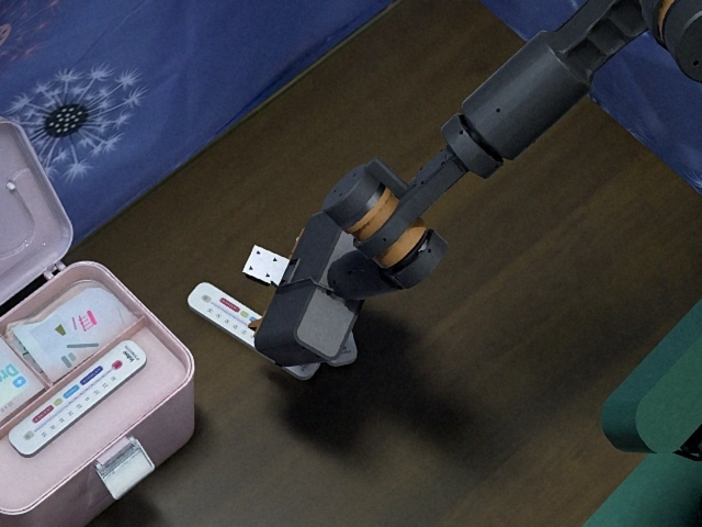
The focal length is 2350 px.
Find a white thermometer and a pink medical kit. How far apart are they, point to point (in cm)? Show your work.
White thermometer: at (24, 434), depth ≈ 205.4 cm
Pink medical kit: at (104, 480), depth ≈ 203.8 cm
Gap across the image ≈ 8.2 cm
Depth gap = 205.4 - 203.8 = 1.6 cm
Total distance = sqrt(gap across the image^2 + depth gap^2) = sqrt(8.2^2 + 1.6^2) = 8.4 cm
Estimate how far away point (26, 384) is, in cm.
207.4
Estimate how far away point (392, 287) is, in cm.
191.5
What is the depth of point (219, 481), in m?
2.163
